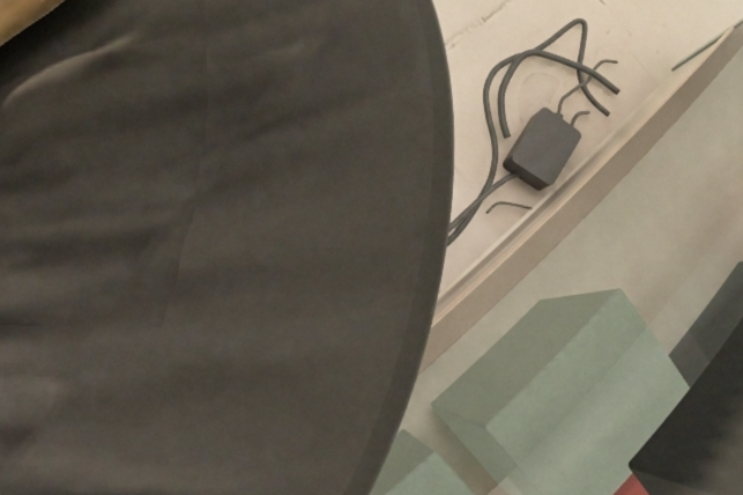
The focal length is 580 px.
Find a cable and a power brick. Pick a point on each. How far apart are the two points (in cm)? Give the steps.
Cable: pixel (519, 58), depth ≈ 59.5 cm
Power brick: pixel (545, 133), depth ≈ 56.8 cm
Gap across the image ≈ 8.9 cm
Depth gap = 59.5 − 56.8 = 2.7 cm
Distance = √(gap across the image² + depth gap²) = √(8.9² + 2.7²) = 9.3 cm
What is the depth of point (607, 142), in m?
0.570
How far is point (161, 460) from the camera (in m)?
0.084
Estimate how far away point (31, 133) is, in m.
0.091
